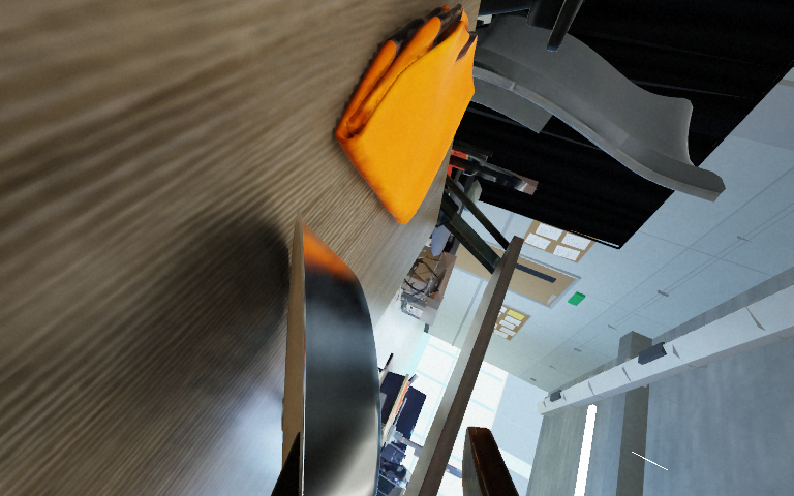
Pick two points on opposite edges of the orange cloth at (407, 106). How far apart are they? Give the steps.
True size ≈ 12.7 cm
Endpoints: (369, 184), (459, 3)
Size in the image = √((459 − 369)² + (184 − 3)²) = 202 px
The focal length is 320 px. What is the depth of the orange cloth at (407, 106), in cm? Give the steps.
Depth = focal length × true size / size in the image = 320 × 12.7 / 202 = 20.1 cm
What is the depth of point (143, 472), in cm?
13.2
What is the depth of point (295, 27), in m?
0.114
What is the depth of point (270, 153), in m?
0.127
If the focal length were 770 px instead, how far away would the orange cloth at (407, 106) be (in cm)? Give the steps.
Depth = focal length × true size / size in the image = 770 × 12.7 / 202 = 48.4 cm
